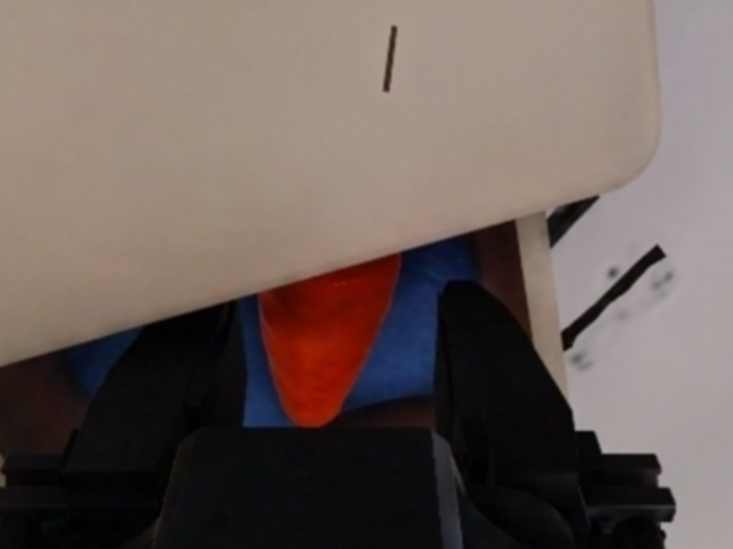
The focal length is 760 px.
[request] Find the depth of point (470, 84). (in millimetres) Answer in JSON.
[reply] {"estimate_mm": 114}
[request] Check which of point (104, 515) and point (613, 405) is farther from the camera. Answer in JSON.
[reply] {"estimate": "point (613, 405)"}
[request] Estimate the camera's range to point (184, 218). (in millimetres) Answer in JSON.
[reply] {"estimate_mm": 113}
